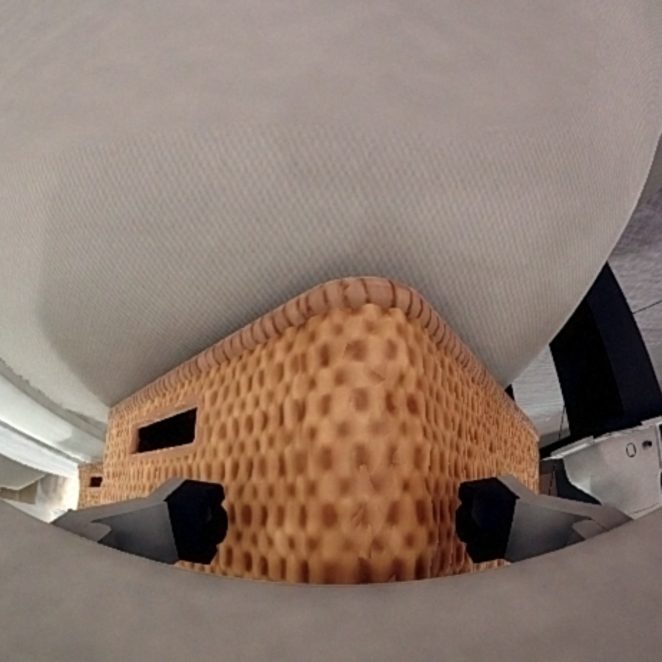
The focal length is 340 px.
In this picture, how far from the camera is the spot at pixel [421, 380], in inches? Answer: 4.1 inches
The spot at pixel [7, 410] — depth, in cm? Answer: 24.7 centimetres
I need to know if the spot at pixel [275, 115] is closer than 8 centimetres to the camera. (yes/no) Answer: No
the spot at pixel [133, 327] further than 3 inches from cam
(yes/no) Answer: Yes
